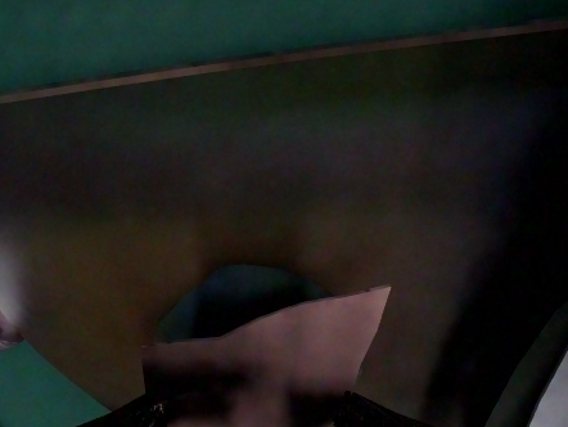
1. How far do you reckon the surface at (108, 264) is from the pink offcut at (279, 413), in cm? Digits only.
8.5
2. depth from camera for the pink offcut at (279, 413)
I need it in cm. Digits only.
13.1
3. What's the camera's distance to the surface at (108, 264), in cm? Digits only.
14.6
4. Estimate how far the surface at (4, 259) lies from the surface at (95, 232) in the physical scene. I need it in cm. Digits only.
4.2
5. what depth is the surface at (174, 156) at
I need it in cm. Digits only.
12.7
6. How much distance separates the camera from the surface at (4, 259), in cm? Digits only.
14.2
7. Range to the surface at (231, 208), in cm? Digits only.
13.9
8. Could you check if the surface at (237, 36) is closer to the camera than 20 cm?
Yep
